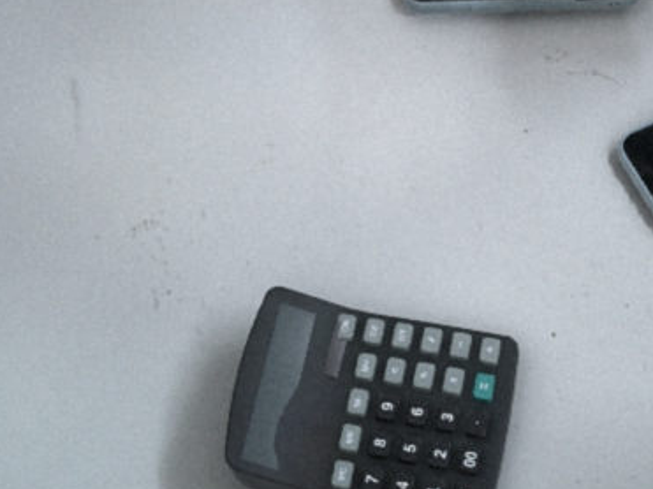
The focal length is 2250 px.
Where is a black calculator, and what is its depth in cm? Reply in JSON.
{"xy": [439, 423], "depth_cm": 120.0}
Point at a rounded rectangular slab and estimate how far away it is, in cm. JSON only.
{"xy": [458, 6], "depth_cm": 137.9}
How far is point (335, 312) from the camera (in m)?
1.235
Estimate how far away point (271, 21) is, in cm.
139.6
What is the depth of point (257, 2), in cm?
140.6
